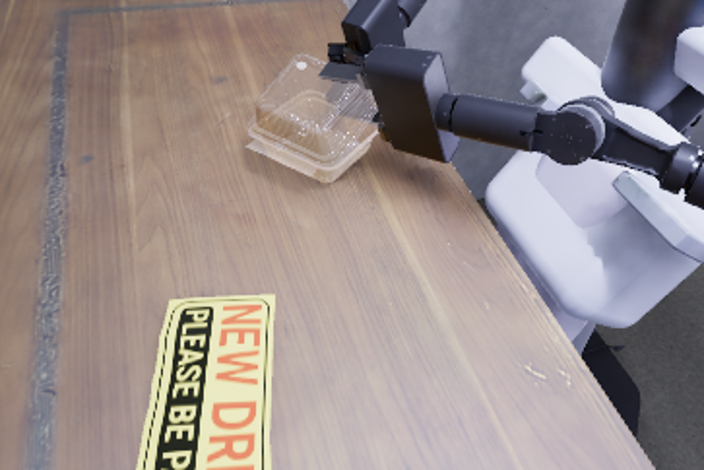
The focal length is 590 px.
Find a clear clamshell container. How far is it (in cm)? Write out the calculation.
Location: (303, 136)
Edges: (261, 91), (369, 147)
Apparent span = sqrt((369 - 261)^2 + (147 - 91)^2) = 122 px
True span: about 15.0 cm
Distance from the camera = focal length * true span / apparent span = 590 * 15.0 / 122 = 72.5 cm
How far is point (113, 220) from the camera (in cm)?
64.4
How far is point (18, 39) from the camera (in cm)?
90.9
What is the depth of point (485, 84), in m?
1.754
